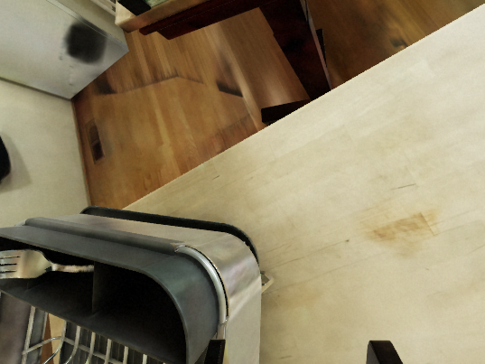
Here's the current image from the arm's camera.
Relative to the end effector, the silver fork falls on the left.
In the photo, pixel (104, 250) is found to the left of the gripper.
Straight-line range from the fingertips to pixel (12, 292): 11.7 in.
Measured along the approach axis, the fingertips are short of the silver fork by 5.4 in.
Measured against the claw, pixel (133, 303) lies left.
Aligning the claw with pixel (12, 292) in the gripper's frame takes 9.8 in left and 3.7 in down.
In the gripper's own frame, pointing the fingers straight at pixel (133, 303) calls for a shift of 4.9 in left and 3.4 in down.
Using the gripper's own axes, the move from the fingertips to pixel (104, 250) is 5.6 in left, 1.5 in down and 4.4 in forward.
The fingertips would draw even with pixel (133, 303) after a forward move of 4.3 in.
